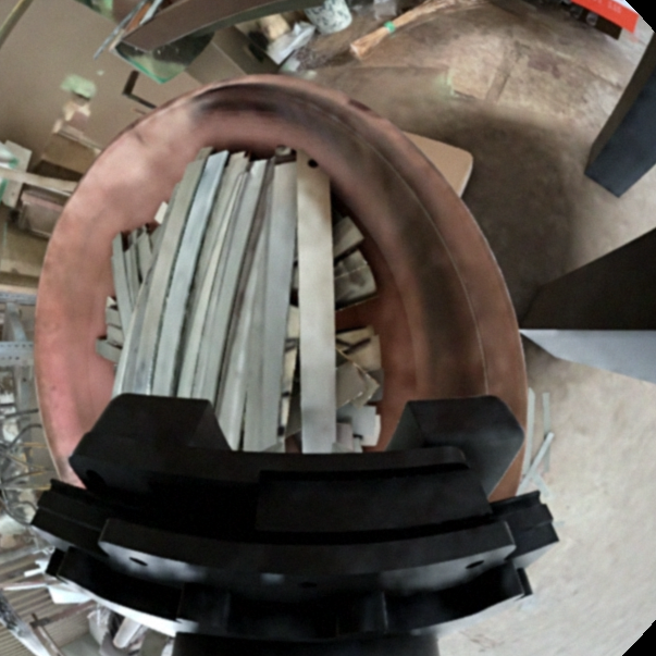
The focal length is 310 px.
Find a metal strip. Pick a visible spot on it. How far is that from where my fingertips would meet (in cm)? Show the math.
Where the fingertips would meet: at (308, 448), depth ≈ 15.3 cm
Metal strip: at (310, 288), depth ≈ 17.6 cm
Forward = object depth - fingertip depth = 17.6 - 15.3 = 2.3 cm
Right of the fingertips ≈ 0.1 cm
Down from the fingertips ≈ -8.4 cm
Total distance = √(forward² + right² + down²) = √(2.3² + 0.1² + (-8.4)²) = 8.7 cm
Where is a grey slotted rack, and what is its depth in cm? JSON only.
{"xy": [15, 359], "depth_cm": 52.1}
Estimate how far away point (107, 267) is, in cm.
31.2
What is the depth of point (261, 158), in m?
0.217
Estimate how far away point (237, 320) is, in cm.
18.8
